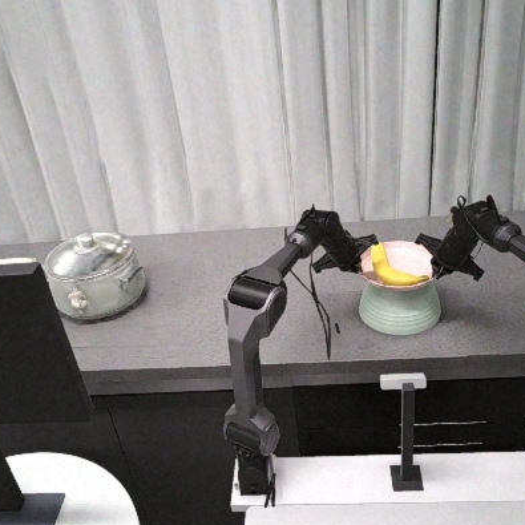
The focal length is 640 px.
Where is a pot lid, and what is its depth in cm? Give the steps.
Location: (93, 247)
Edge pixels: (45, 270), (132, 241)
Span in the image = √((132 - 45)² + (270 - 241)²) = 92 px
Real span ≈ 23.2 cm
Depth = focal length · real span / span in the image = 640 · 23.2 / 92 = 161.4 cm
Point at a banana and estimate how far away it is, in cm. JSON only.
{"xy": [394, 275], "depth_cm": 138.7}
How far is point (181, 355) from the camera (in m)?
1.488
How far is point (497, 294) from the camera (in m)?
1.526
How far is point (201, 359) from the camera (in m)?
1.468
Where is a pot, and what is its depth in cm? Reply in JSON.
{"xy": [117, 295], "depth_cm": 161.3}
